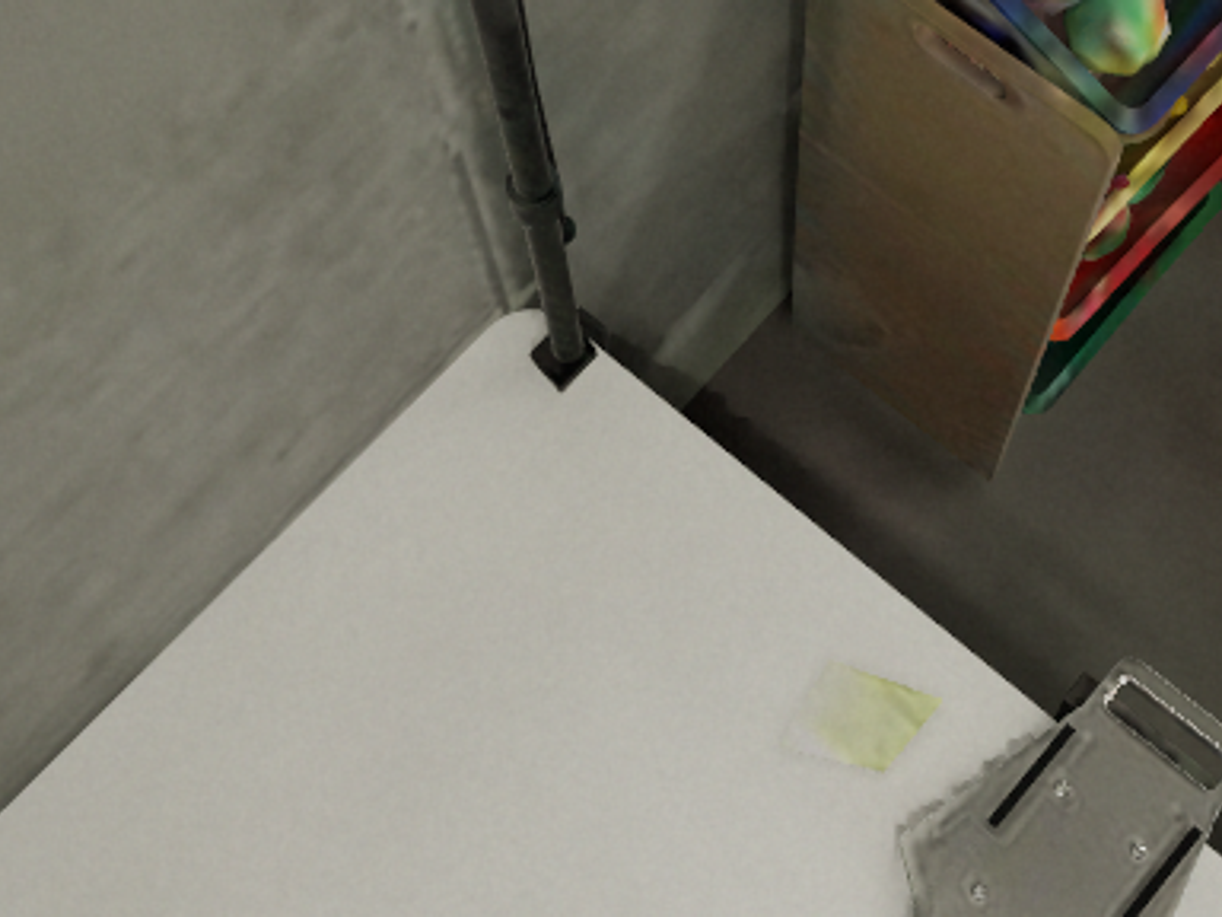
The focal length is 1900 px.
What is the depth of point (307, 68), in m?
1.091
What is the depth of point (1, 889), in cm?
140.9
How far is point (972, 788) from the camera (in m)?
1.377
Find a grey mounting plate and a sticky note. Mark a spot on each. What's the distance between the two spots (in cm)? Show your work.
Grey mounting plate: at (1093, 800), depth ~ 137.0 cm
Sticky note: at (857, 737), depth ~ 141.2 cm
Difference across the image ~ 17.0 cm
Depth difference = 141.2 - 137.0 = 4.2 cm
Total distance = sqrt(difference across the image**2 + depth difference**2) = sqrt(17.0**2 + 4.2**2) = 17.5 cm
